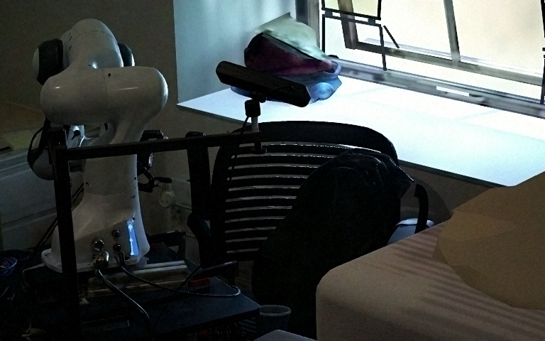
**Would you say the spot at x=140, y=258 sits under 21 feet away from the camera? Answer yes or no.**
yes

**Would you say the spot at x=204, y=214 sits under 30 feet away from the camera? Answer yes or no.**
yes

**Would you say the spot at x=162, y=317 sits under 6.2 feet away from the camera? Answer yes or no.**
no

**Would you say the spot at x=289, y=139 sits under 30 feet away from the camera? Answer yes or no.**
yes

**Would you say the spot at x=171, y=73 sits under 8 feet away from the camera? Answer yes or no.**
no

